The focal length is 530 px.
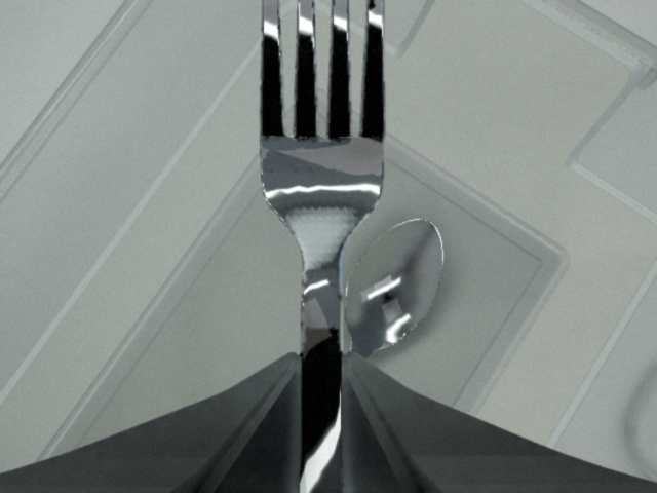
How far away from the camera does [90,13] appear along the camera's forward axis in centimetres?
26.9

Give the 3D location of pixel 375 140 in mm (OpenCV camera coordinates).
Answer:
(9, -21, 105)

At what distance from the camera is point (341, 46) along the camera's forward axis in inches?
4.00

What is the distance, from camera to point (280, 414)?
6.1cm

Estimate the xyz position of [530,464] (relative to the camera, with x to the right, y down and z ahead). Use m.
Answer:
(0.013, 0.014, 0.033)

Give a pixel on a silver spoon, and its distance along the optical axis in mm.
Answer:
(391,283), 246 mm

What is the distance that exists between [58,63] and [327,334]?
9.66 inches

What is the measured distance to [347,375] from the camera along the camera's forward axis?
7.2 centimetres

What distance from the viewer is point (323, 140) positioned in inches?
4.16

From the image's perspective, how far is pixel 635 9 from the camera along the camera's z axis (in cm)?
27.3

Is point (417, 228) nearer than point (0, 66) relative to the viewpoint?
Yes

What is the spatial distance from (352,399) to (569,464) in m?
0.033

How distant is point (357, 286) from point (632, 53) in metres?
0.142

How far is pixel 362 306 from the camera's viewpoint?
24.5cm

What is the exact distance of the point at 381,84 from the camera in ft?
0.338

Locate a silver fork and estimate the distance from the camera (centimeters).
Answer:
(341, 188), 10.5 centimeters

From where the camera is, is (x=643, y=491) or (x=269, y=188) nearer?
(x=643, y=491)

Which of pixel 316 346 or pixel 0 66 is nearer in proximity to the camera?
pixel 316 346

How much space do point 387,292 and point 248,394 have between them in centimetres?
19.3
